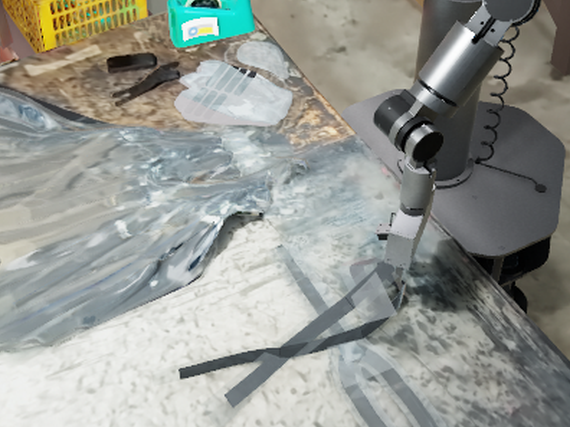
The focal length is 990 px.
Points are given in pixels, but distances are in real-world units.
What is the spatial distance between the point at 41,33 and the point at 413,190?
3.770 ft

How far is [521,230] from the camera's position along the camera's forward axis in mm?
2456

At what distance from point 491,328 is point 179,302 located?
1.794 ft

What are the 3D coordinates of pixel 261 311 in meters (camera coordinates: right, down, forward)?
(-0.043, 0.175, 1.777)

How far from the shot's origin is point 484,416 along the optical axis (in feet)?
5.372

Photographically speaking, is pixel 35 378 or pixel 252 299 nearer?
pixel 35 378

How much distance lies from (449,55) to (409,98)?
11.3 cm

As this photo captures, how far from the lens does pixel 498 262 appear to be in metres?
2.439

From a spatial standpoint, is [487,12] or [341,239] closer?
[487,12]

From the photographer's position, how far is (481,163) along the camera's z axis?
102.71 inches

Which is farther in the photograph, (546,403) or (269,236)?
(269,236)

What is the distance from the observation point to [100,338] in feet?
5.658

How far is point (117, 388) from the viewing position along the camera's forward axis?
1654 millimetres

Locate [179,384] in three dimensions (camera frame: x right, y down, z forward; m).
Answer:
(-0.178, 0.288, 1.664)

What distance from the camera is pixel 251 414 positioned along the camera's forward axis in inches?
64.10

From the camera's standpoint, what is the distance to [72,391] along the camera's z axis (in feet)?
5.400

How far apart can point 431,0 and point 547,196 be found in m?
0.629
